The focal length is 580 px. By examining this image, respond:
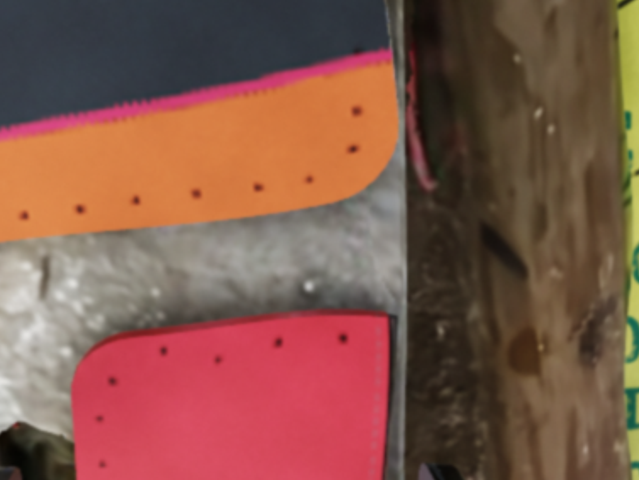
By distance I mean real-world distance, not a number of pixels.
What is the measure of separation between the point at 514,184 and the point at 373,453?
0.08 m

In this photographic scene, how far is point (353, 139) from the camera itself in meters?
0.12

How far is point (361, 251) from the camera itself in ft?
0.44

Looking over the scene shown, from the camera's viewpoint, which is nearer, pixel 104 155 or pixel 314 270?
pixel 104 155

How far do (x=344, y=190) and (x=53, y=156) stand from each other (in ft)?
0.20

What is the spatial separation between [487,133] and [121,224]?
0.320ft

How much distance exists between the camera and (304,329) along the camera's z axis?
0.13 m

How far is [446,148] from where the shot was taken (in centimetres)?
15.8

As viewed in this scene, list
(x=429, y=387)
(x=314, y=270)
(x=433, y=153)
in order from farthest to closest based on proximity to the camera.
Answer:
(x=429, y=387)
(x=433, y=153)
(x=314, y=270)

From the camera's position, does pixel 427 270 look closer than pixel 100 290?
No

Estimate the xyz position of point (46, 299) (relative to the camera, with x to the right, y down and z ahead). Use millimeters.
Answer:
(-61, 13, 123)

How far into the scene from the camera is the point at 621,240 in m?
0.18

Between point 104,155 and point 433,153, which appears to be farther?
point 433,153

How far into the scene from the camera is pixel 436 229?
0.539 feet

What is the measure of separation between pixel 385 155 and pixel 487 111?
5.0 cm

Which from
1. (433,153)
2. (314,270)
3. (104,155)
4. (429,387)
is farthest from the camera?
(429,387)

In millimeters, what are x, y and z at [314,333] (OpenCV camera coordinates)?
(-2, 20, 130)

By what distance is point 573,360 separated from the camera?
187mm

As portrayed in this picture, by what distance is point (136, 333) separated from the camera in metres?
0.12

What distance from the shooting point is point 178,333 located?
0.404ft

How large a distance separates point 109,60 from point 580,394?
165mm

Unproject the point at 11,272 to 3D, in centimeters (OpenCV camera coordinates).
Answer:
(-6.8, 0.7, 11.9)
